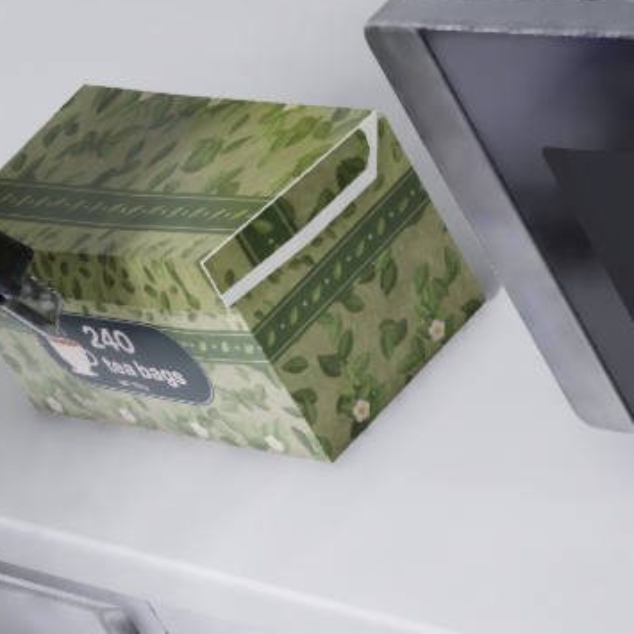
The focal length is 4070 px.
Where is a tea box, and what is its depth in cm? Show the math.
Position in the image: (288, 279)
Edge pixels: (208, 440), (238, 100)
Apparent size = sqrt((238 - 208)**2 + (440 - 100)**2) = 341 px
Real size ~ 17.7 cm
Distance from the camera = focal length * real size / apparent size = 4070 * 17.7 / 341 = 211.3 cm
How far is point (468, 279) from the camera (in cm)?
207.2
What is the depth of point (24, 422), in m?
2.23
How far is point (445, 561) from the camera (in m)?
1.91
